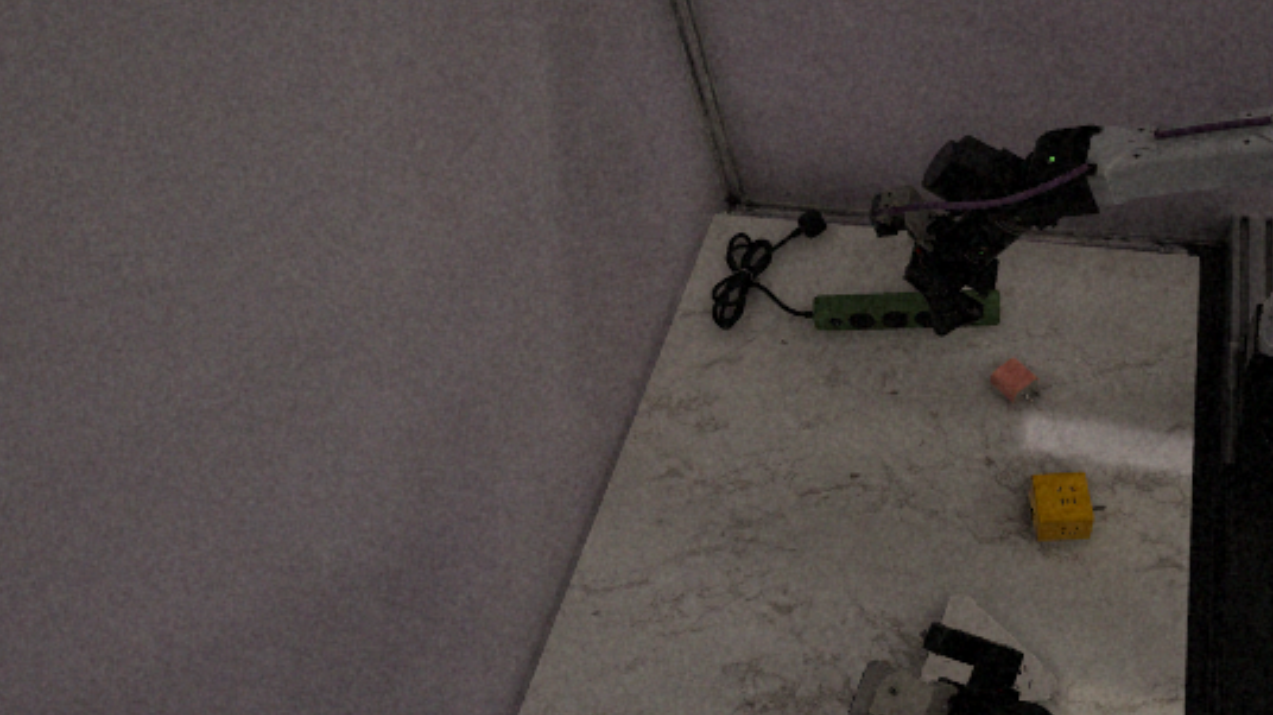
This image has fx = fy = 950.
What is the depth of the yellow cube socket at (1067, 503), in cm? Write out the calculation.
Actual size ~ 7.5 cm
Opposite edges: (1065, 473), (1070, 538)
Apparent size = sqrt((1070 - 1065)**2 + (538 - 473)**2) = 65 px
Depth = focal length * actual size / apparent size = 950 * 7.5 / 65 = 109.6 cm
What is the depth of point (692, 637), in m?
1.116
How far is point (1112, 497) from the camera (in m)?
1.108
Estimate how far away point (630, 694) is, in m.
1.092
